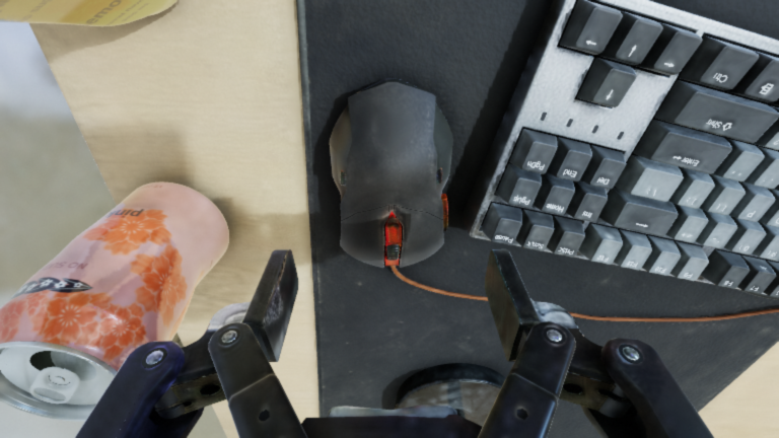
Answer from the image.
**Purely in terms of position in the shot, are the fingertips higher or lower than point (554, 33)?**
lower

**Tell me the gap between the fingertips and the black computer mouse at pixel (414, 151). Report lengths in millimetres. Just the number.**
50

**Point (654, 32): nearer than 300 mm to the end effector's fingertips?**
yes

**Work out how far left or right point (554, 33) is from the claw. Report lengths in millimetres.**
right: 72

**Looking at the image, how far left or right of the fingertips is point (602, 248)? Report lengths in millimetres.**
right: 121

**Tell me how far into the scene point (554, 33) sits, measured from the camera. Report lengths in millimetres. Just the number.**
153

